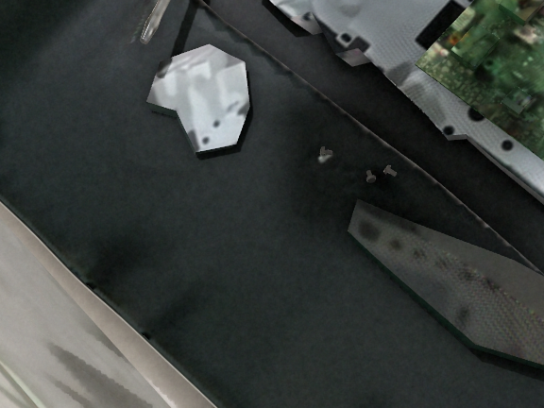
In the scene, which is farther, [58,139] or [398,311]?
[58,139]

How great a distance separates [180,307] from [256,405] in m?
0.070

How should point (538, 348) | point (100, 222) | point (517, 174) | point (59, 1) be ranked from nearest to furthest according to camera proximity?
point (538, 348) → point (517, 174) → point (100, 222) → point (59, 1)

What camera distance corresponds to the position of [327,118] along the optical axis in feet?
1.687

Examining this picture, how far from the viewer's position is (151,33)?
516 millimetres

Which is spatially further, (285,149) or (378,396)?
(285,149)

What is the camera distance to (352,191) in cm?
49.9

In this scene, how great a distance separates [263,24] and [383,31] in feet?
0.256

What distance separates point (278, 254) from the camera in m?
0.495

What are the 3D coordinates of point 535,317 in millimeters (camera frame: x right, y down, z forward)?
(136, 59, 454)

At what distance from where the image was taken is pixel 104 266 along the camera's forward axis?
1.671 feet

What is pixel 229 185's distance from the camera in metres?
0.512

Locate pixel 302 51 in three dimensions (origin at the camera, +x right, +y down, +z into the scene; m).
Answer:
(0.019, -0.094, 0.538)

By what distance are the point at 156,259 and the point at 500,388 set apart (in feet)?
0.665

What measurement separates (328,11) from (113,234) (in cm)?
18.7

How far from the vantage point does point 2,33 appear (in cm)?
55.1

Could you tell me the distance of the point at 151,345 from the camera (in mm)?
493
